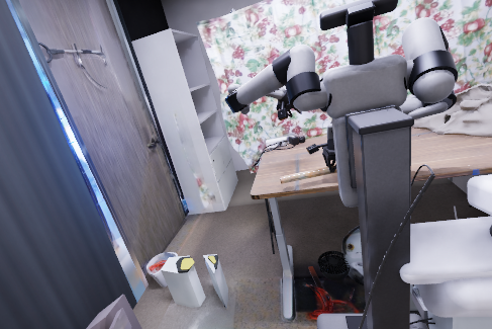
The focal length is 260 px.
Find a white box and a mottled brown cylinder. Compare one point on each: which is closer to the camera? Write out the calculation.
White box: at (193, 292), depth ≈ 176.8 cm
Mottled brown cylinder: at (319, 172), depth ≈ 113.0 cm
Depths: 113.0 < 176.8
Answer: mottled brown cylinder
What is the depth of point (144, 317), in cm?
185.2
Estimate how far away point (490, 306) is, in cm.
64.6
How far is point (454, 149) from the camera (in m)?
1.138
